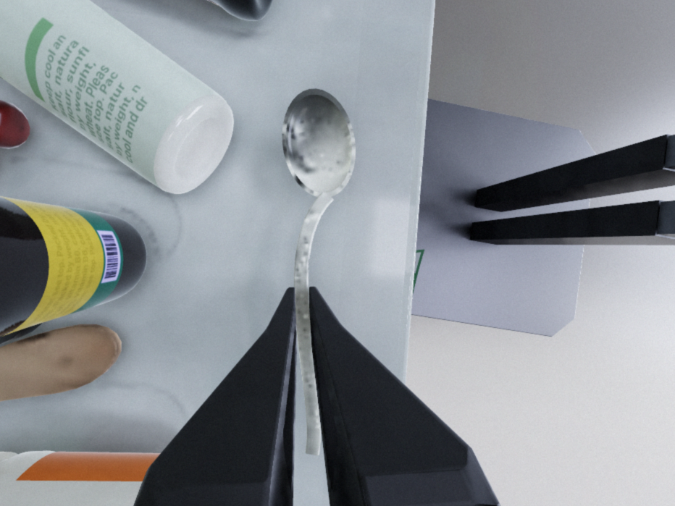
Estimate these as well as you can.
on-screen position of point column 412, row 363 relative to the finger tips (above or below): below
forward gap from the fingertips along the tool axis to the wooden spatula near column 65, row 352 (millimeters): 6
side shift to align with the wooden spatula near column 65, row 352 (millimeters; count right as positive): -130
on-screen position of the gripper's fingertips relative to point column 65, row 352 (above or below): above
